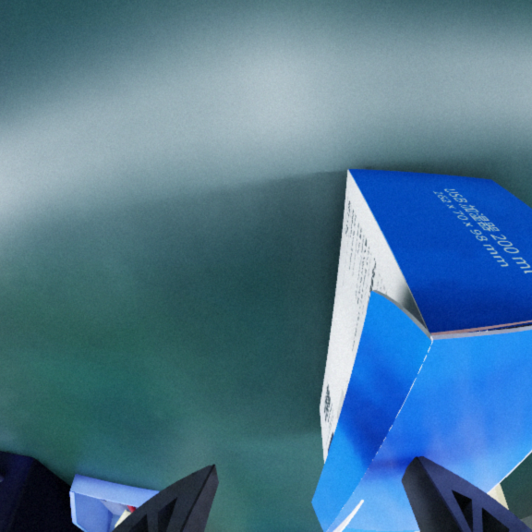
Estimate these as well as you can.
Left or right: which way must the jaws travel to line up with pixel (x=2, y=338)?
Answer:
left
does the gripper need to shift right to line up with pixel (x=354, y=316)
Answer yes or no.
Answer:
yes
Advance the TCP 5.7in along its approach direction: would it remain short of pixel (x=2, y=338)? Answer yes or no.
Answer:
no
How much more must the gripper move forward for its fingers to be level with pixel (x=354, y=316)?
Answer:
around 6.0cm
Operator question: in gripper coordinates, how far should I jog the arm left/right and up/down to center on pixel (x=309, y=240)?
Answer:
0.5cm to the right, 4.2cm up
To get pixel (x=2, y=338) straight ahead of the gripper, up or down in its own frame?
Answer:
down
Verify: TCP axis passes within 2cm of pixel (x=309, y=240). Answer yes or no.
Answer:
no
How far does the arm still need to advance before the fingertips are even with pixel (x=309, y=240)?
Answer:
around 9.7cm
